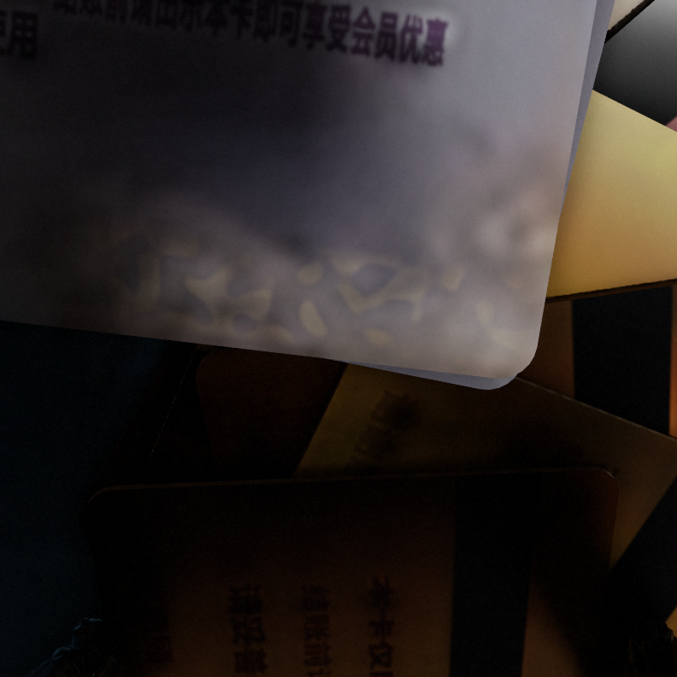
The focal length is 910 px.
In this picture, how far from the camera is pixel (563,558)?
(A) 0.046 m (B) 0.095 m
(B)
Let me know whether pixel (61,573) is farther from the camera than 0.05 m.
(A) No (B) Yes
(B)
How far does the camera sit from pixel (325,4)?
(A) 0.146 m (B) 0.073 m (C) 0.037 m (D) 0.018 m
(B)
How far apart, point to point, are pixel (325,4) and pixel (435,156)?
0.015 m.
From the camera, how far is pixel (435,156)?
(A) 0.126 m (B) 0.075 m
(B)
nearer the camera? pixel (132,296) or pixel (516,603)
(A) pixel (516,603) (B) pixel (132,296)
(B)
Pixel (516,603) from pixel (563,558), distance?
0.007 m.
